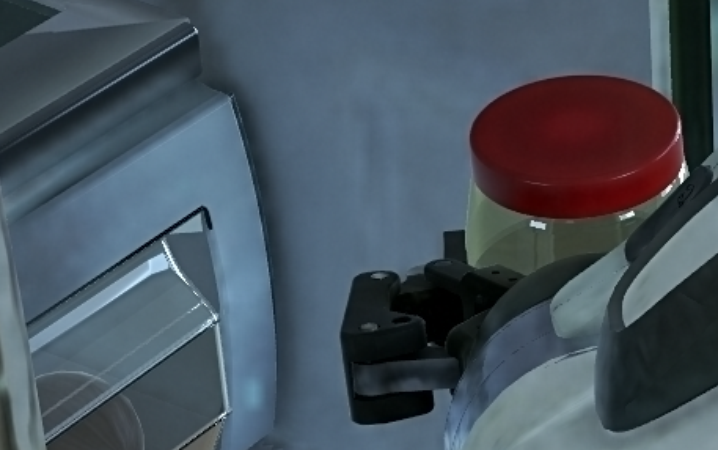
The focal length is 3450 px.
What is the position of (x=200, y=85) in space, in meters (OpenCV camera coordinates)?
(-0.062, -0.054, 1.342)

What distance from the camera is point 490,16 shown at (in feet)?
4.046

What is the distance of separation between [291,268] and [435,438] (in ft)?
0.290

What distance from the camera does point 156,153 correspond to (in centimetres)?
131.2

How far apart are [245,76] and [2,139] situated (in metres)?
0.109

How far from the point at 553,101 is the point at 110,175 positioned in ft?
1.028

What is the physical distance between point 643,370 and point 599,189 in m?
0.242

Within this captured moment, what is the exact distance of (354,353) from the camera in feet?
3.125

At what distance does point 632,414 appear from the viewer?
747mm

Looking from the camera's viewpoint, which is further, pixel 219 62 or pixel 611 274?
pixel 219 62

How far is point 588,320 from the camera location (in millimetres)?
835

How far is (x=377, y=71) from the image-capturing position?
1.283 meters

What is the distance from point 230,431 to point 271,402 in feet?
0.080

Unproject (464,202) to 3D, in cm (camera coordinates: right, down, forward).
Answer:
(3.9, -0.9, 128.9)

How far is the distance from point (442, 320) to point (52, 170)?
326mm

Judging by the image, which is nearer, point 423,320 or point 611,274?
point 611,274

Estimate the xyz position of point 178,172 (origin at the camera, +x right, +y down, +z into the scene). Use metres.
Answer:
(-0.069, -0.020, 1.321)

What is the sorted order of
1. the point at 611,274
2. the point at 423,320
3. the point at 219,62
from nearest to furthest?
the point at 611,274
the point at 423,320
the point at 219,62

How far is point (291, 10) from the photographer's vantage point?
1299 mm

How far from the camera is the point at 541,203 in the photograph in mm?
989

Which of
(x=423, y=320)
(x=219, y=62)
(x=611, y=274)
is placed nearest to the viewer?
(x=611, y=274)

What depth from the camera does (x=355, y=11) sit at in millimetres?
1276
